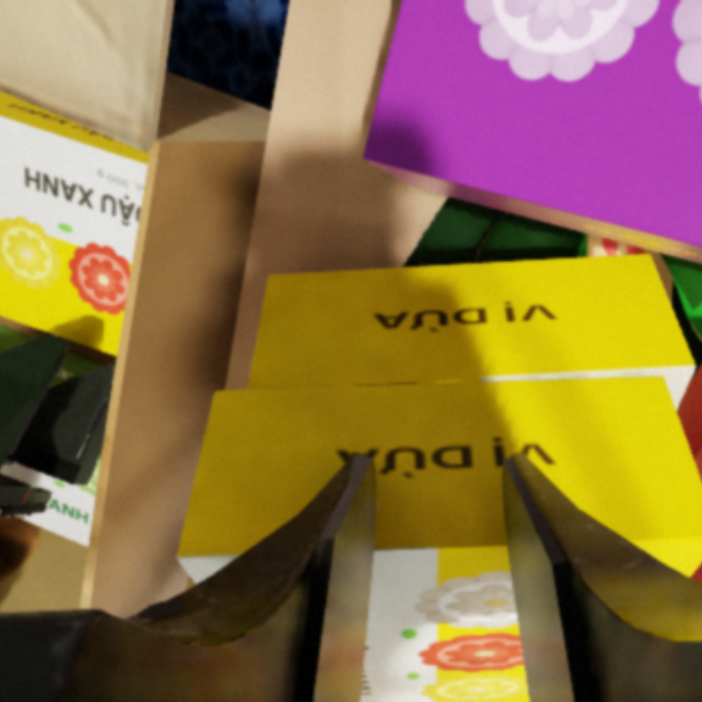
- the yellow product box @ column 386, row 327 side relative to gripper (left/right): left
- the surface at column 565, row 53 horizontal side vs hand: right
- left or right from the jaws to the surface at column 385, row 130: left
